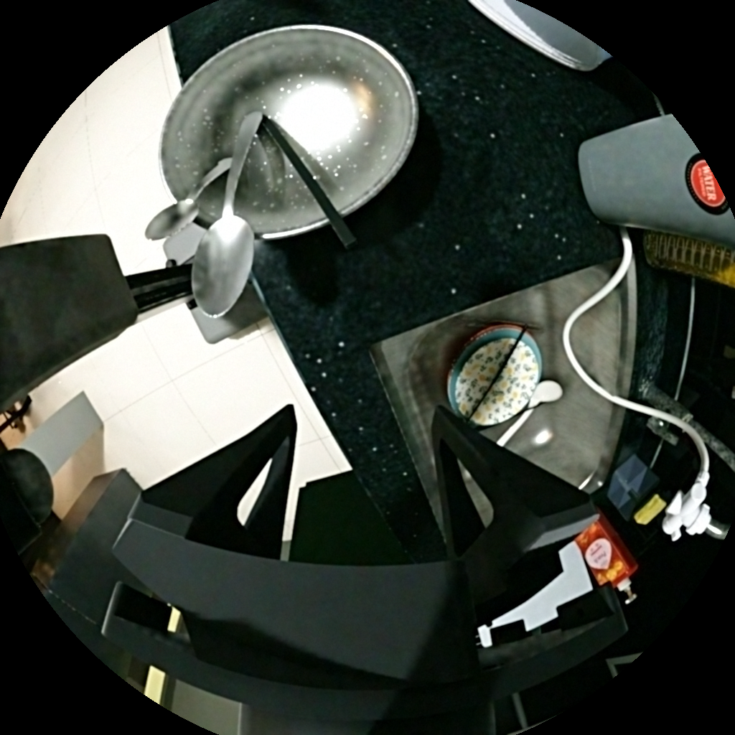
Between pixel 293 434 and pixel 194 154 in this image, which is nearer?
pixel 293 434

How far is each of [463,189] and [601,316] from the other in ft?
1.14

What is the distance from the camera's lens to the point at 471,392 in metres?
0.54

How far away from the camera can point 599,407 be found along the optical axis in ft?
1.33

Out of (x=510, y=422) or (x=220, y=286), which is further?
(x=510, y=422)

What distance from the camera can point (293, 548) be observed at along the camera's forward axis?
1035mm

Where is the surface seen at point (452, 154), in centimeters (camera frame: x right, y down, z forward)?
(7.7, -19.3, 18.7)

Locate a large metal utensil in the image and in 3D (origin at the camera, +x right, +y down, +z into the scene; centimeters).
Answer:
[235,247], at (-8.0, -7.3, 14.3)

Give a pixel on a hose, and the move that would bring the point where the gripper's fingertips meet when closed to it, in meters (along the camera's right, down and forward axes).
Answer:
(609, 286), offset (0.341, -0.134, 0.147)

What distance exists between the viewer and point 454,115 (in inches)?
6.63

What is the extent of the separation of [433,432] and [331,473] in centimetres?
148.4

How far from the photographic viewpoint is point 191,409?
49.03 inches

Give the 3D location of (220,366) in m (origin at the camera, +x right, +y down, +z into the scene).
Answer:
(-0.692, -0.005, 1.162)

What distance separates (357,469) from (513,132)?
0.42 m

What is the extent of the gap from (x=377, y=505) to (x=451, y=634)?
36.4 centimetres

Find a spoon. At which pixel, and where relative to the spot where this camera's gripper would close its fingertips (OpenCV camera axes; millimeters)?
(176, 214), offset (-124, -120, 11)

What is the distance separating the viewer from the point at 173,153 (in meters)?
0.12

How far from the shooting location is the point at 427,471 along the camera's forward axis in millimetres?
373

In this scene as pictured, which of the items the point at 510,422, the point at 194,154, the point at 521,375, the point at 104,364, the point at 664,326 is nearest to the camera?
the point at 194,154

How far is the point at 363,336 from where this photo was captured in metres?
0.25
